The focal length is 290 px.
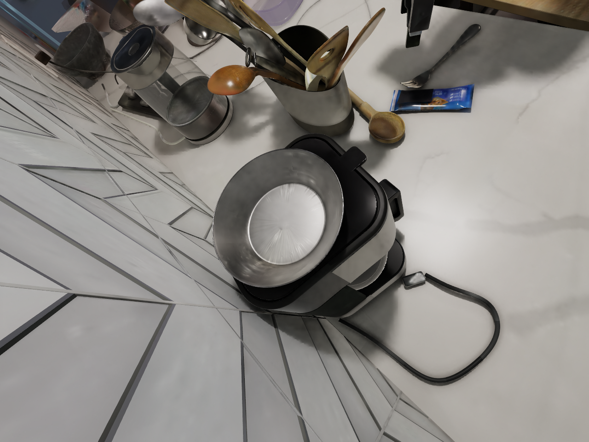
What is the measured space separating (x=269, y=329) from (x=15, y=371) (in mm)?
207

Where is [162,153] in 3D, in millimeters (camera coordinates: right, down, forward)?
(-374, -191, 828)

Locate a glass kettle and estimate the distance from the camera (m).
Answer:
(162, 76), 0.596 m

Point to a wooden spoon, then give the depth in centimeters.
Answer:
(388,125), 55.9 centimeters

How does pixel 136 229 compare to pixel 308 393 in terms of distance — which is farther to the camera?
pixel 136 229

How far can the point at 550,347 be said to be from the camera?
37.1cm

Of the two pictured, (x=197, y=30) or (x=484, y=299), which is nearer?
(x=484, y=299)

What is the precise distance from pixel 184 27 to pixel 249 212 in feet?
1.274

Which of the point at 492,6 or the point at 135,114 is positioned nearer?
the point at 492,6

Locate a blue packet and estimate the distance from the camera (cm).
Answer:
[428,99], 53.7 cm

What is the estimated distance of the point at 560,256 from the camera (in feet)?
1.300

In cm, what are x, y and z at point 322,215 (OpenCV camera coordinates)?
(2.7, -0.5, 27.6)

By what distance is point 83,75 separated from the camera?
43.20 inches

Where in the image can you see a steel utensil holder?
(324, 116)

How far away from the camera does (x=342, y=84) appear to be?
0.488 metres

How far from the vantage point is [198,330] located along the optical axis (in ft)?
0.639

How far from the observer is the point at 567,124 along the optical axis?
444 mm

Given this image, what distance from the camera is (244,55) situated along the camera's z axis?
0.821 m

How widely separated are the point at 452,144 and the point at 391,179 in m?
0.115

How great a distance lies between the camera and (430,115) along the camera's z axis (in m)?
0.538

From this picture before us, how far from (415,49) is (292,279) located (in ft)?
1.940
